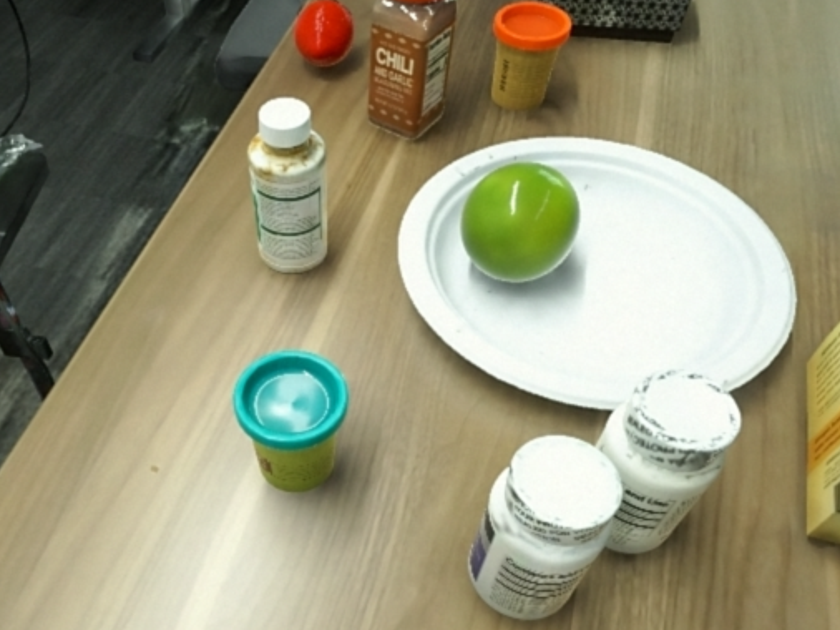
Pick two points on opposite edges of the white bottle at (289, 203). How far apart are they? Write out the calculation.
True size ≈ 4.1 cm
Edge pixels: (254, 206), (326, 200)
Size in pixels = √((326 - 254)² + (206 - 200)²) = 72 px
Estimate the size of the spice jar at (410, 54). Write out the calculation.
True size ≈ 8.6 cm
Edge pixels: (403, 137), (415, 3)
Size in pixels = √((415 - 403)² + (137 - 3)²) = 135 px
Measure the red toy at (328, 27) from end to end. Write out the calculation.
True size ≈ 4.5 cm
Edge pixels: (302, 54), (346, 10)
Size in pixels = √((346 - 302)² + (54 - 10)²) = 62 px
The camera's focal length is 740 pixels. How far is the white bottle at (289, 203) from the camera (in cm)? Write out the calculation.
Depth = focal length × true size / size in pixels = 740 × 4.1 / 72 = 42.1 cm
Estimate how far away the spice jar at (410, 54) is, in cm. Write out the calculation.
Depth = focal length × true size / size in pixels = 740 × 8.6 / 135 = 47.1 cm
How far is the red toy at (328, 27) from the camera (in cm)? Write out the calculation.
Depth = focal length × true size / size in pixels = 740 × 4.5 / 62 = 53.7 cm
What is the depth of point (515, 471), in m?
0.27
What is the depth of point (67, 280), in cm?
195.7
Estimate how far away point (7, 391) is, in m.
1.75
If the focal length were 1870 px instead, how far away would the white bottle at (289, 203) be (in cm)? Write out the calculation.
Depth = focal length × true size / size in pixels = 1870 × 4.1 / 72 = 106.5 cm
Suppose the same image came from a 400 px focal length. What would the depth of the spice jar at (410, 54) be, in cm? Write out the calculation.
Depth = focal length × true size / size in pixels = 400 × 8.6 / 135 = 25.5 cm
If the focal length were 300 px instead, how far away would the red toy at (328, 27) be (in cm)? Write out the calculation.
Depth = focal length × true size / size in pixels = 300 × 4.5 / 62 = 21.8 cm
